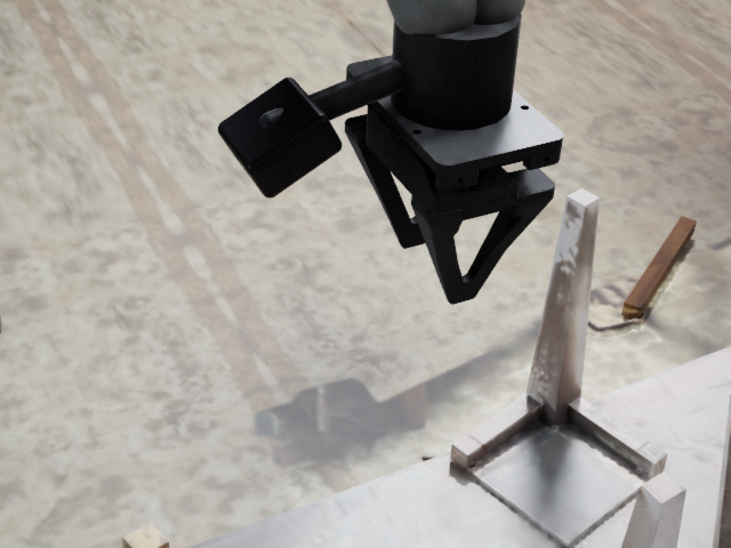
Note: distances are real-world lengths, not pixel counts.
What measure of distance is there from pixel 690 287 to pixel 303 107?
2.033 meters

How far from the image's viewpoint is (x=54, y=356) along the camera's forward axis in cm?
224.6

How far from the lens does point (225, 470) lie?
2036mm

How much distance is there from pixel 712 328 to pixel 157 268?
1.069 meters

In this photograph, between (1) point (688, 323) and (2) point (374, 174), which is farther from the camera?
(1) point (688, 323)

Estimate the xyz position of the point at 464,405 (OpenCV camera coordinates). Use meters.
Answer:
(0.171, 0.228, 2.176)

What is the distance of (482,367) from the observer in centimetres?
225.9

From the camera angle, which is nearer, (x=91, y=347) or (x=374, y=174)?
(x=374, y=174)

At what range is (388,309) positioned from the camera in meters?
2.382

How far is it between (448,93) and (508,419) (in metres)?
0.437

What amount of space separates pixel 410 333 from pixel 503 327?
0.176 meters

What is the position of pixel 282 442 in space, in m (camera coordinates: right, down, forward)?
(-0.138, 0.280, 2.092)

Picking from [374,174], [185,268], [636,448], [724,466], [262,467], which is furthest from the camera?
[185,268]

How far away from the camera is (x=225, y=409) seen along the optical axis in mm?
2151

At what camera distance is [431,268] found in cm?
248.9

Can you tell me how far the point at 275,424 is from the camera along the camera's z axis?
6.976 ft

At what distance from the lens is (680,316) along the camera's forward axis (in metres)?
2.392
